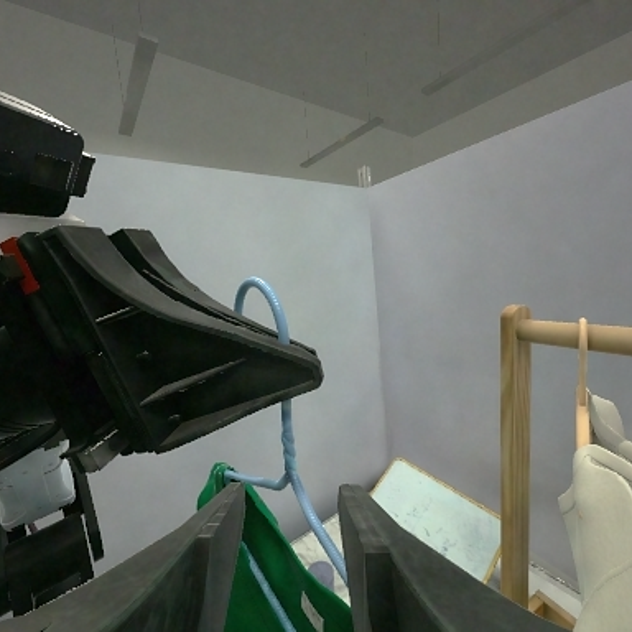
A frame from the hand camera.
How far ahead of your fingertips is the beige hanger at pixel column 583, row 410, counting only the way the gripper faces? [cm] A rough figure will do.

19 cm

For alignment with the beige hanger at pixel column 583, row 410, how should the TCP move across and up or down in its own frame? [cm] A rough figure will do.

32 cm right, then 16 cm down

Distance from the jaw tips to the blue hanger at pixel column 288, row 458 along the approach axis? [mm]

32 mm

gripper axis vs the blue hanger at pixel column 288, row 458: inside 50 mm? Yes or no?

yes

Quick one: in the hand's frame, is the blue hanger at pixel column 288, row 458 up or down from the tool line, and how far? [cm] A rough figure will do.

3 cm down

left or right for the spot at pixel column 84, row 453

left

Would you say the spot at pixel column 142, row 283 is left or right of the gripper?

left

